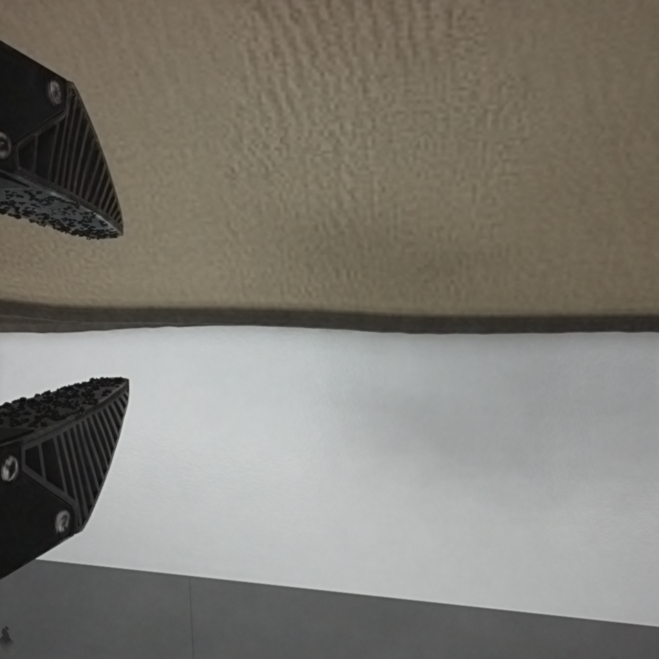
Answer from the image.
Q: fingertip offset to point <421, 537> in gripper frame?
Right by 9.3 cm, down by 12.2 cm, forward by 16.9 cm.
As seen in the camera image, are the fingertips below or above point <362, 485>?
Above.
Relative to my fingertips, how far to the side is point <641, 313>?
Right by 18.3 cm.
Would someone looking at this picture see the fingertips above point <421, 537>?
Yes.
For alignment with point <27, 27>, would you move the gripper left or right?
Left.
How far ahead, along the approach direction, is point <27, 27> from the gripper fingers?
4.4 cm.
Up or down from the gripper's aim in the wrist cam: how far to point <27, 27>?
Up by 10.5 cm.
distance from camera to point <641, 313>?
28.0 cm.
